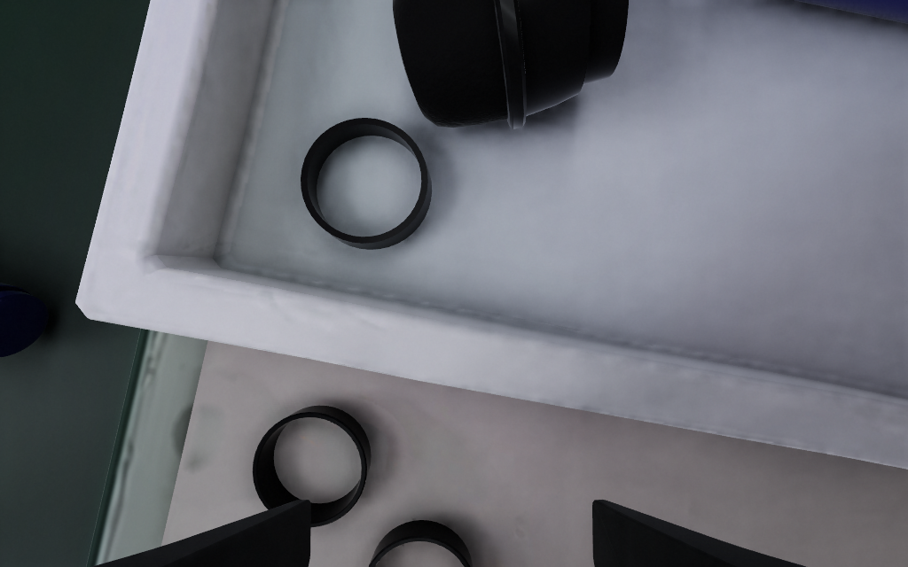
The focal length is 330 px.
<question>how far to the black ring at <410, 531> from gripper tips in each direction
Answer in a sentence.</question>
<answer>Reaching the black ring at <410, 531> means the fingers travel 1.7 cm to the left, 4.1 cm down and 5.8 cm forward.</answer>
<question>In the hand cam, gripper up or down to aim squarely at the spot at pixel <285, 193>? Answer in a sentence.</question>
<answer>Per the wrist feed, pointing the jaws at the spot at pixel <285, 193> needs a move up.</answer>
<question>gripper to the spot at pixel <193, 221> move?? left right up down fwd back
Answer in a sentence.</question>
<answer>The TCP reaches the spot at pixel <193, 221> after a tool-frame translation of 8.2 cm to the left, 7.6 cm up and 2.9 cm forward.</answer>
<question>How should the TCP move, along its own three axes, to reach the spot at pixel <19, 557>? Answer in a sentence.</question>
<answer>In gripper coordinates, the offset from the fingertips to the spot at pixel <19, 557> is 19.3 cm to the left, 6.5 cm down and 7.6 cm forward.</answer>
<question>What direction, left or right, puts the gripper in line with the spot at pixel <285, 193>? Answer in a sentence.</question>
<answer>Compared with the jaws, the spot at pixel <285, 193> is off to the left.</answer>
